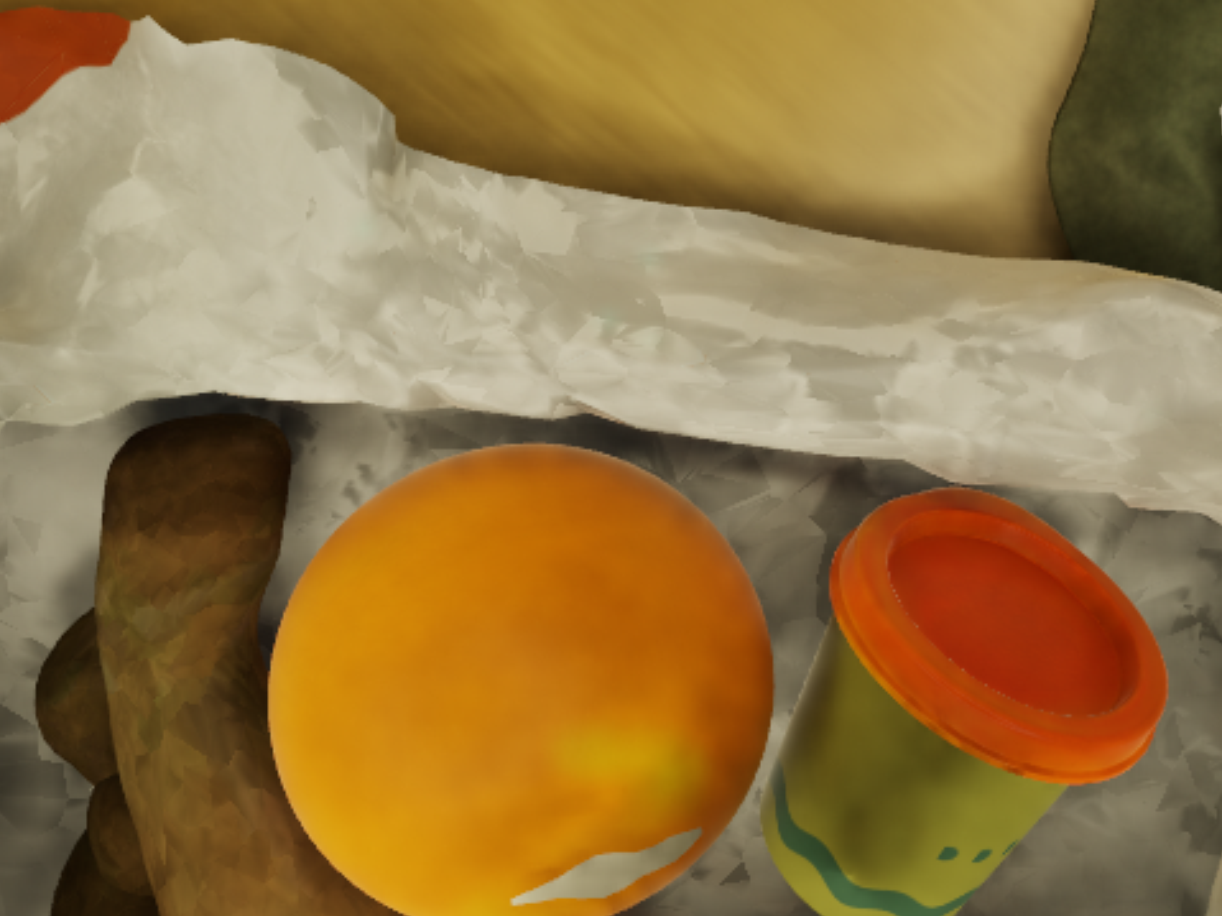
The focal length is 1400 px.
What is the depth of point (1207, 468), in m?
0.185
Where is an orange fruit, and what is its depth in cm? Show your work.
Pixel: (526, 690)
Endpoints: (291, 804), (747, 576)
Apparent size = √((747 - 291)² + (804 - 576)²) = 510 px
Physical size ≈ 6.8 cm
Distance from the camera = focal length × physical size / apparent size = 1400 × 6.8 / 510 = 18.7 cm
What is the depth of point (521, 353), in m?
0.191
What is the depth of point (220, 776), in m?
0.210
